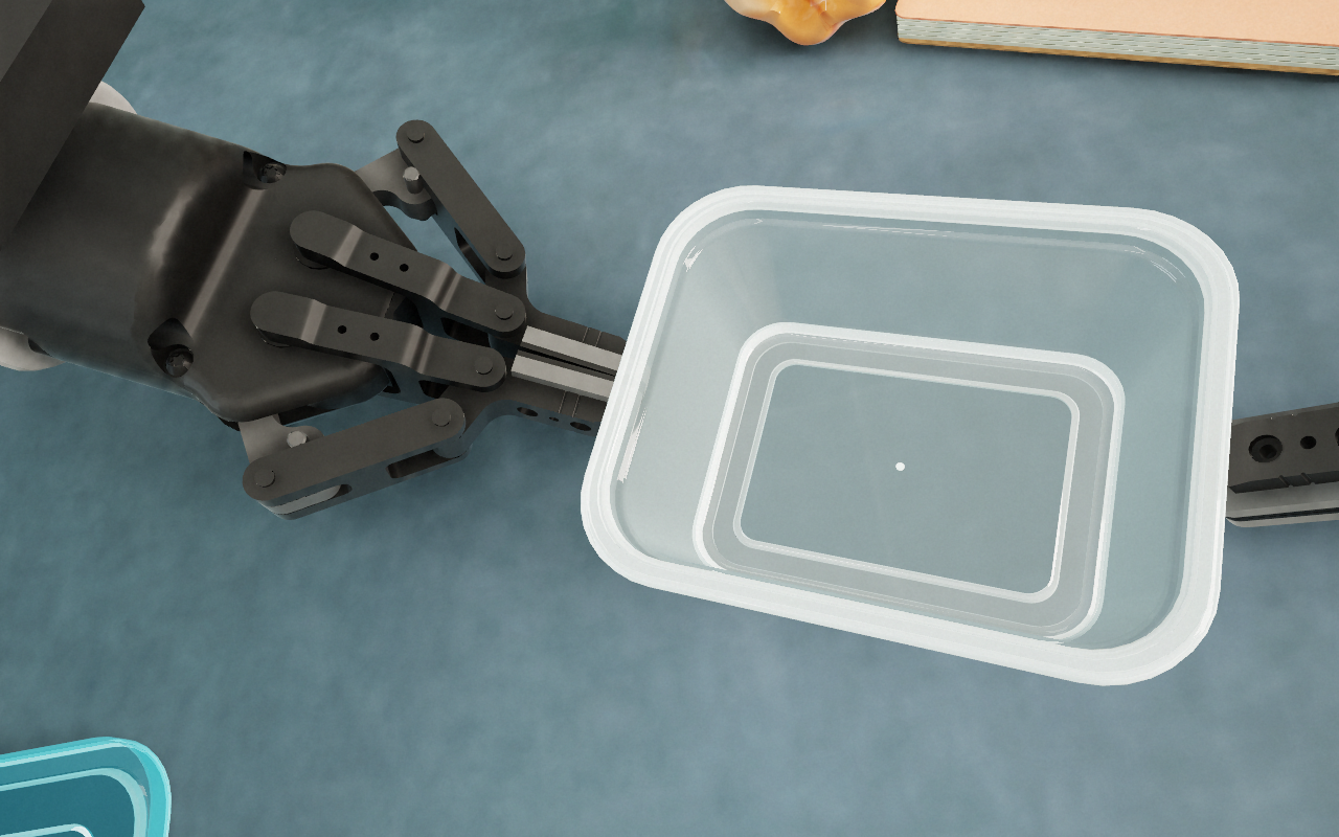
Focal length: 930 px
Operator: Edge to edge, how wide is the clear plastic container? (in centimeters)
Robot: ~14.4 cm
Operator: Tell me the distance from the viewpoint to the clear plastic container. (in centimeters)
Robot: ~27.8 cm
